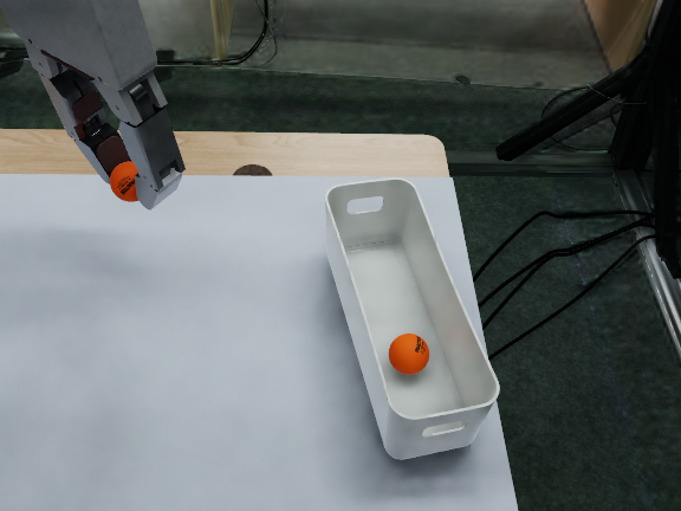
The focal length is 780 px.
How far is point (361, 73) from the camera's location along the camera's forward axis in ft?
7.373

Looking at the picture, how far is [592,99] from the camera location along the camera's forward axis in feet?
5.954

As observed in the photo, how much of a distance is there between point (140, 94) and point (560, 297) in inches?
50.40

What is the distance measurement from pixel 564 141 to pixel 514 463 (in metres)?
0.977

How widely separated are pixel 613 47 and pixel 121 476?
2080 mm

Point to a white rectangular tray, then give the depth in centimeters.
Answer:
(407, 262), 85.8 centimeters

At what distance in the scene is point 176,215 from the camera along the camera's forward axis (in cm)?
90.5

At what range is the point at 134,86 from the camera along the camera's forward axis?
0.658 meters

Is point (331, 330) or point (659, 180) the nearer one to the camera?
point (331, 330)

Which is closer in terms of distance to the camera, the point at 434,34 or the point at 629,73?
the point at 629,73

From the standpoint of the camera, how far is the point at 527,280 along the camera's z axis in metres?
1.760

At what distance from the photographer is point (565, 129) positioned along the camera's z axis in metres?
2.122

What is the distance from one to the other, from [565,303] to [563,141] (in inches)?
22.13

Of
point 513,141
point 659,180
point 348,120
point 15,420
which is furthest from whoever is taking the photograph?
point 348,120

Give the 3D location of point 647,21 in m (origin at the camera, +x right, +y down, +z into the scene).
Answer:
(0.837, -0.637, 2.104)

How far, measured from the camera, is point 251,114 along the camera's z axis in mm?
2098

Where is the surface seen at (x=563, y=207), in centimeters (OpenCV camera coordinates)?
(55.3, -11.9, 192.1)

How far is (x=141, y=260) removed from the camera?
2.817 feet
